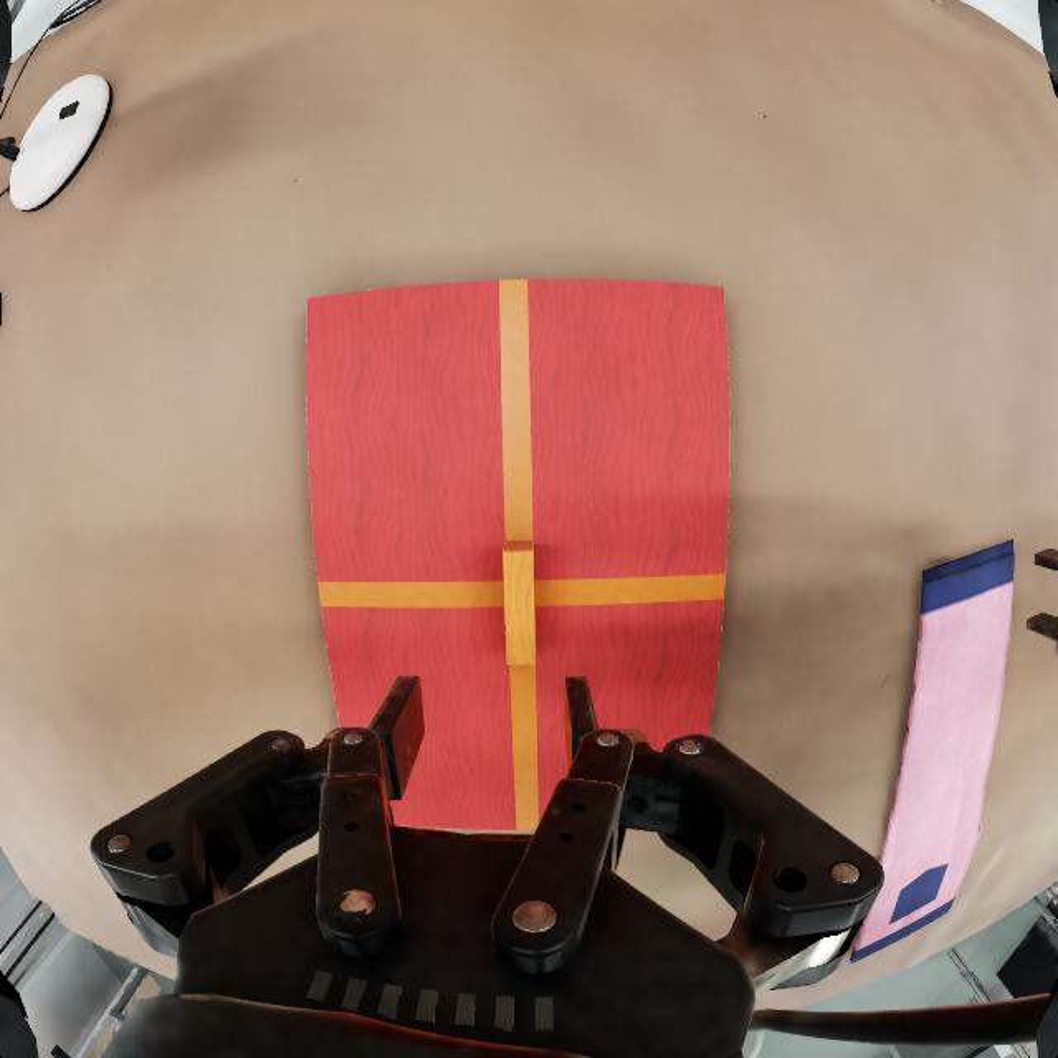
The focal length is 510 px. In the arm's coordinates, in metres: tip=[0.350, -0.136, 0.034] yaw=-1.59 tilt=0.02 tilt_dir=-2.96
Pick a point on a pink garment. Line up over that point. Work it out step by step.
Pink garment: at (971, 615)
Where the gripper would land: (505, 617)
Error right in the image ≈ 0.340 m
Error up in the image ≈ -0.036 m
Image right, in the arm's axes = (cos(yaw), sin(yaw)) = (cos(-1.59), sin(-1.59)) = (-0.019, -1.000)
Image up, in the arm's axes = (-sin(yaw), cos(yaw)) = (1.000, -0.019)
Move = error right · image right + error up · image up = 0.340 · (-0.019, -1.000) + (-0.036) · (1.000, -0.019) = (-0.042, -0.339) m
Goal = tip + move = (0.350, -0.136) + (-0.042, -0.339) = (0.308, -0.475) m
Distance to move = √((-0.042)² + (-0.339)²) = 0.342 m
Lined up before the move (within 0.02 m)? 0.342 ≥ 0.02, so no
